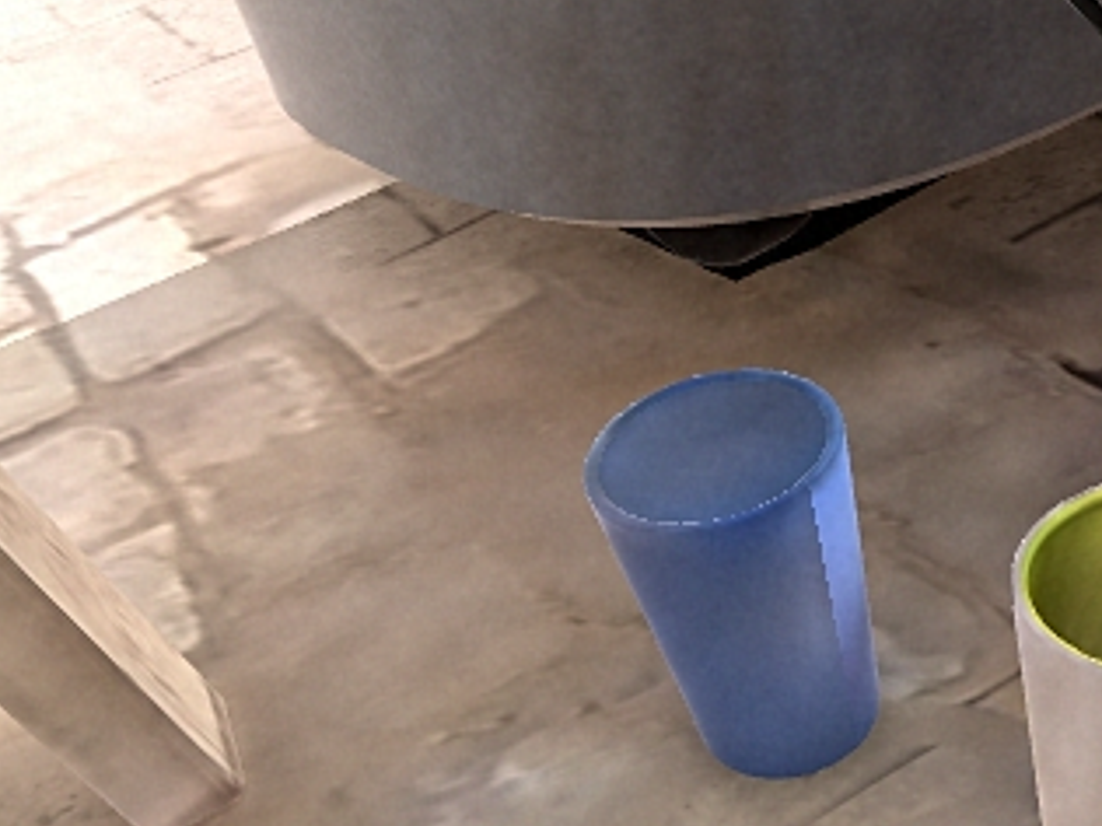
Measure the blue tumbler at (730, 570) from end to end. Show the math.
Actual size ≈ 12.3 cm
Endpoints: (702, 374), (760, 776)
Size in the image = √((760 - 702)² + (776 - 374)²) = 406 px
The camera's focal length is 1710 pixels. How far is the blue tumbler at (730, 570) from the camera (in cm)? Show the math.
Distance from the camera = focal length × actual size / size in the image = 1710 × 12.3 / 406 = 51.8 cm
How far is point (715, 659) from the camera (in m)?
0.490
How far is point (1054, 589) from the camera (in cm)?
45.3
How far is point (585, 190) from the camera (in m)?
0.688
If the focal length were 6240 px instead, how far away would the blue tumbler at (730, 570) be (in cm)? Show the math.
Distance from the camera = focal length × actual size / size in the image = 6240 × 12.3 / 406 = 189.0 cm
